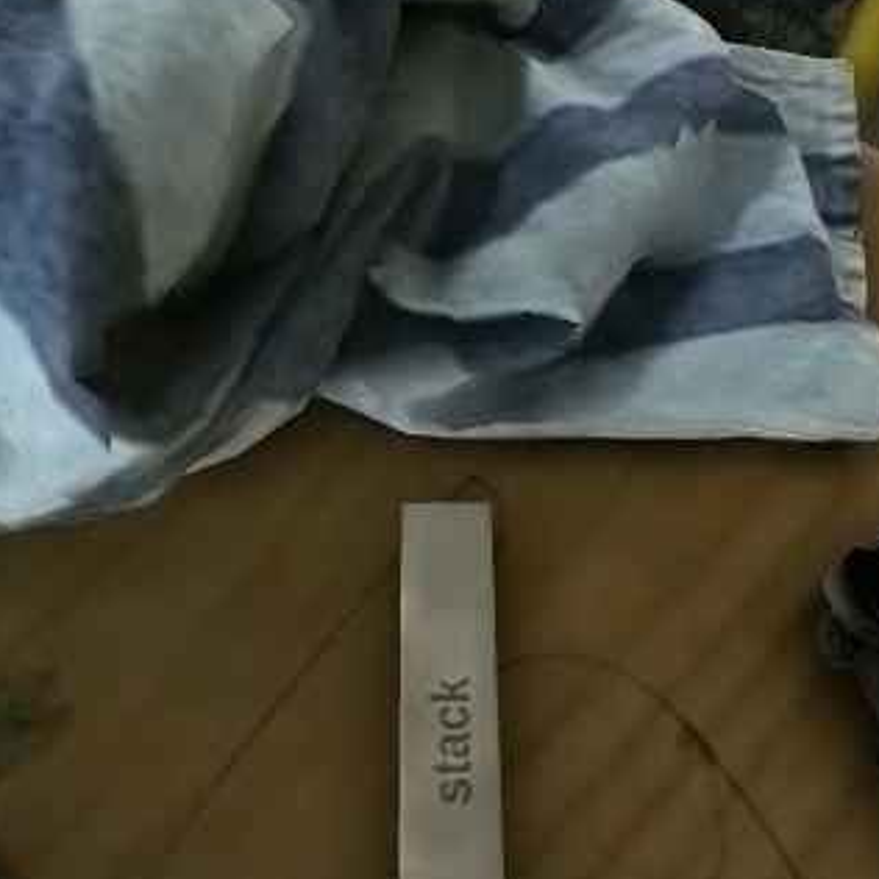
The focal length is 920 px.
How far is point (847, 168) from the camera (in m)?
0.20
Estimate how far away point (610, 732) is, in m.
0.16
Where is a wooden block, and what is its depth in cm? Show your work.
Pixel: (446, 607)
Endpoints: (401, 778), (500, 778)
Apparent span = 500 - 401 = 99 px
Real span ≈ 1.4 cm
Depth = focal length × real span / apparent span = 920 × 1.4 / 99 = 13.0 cm
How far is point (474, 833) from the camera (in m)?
0.13
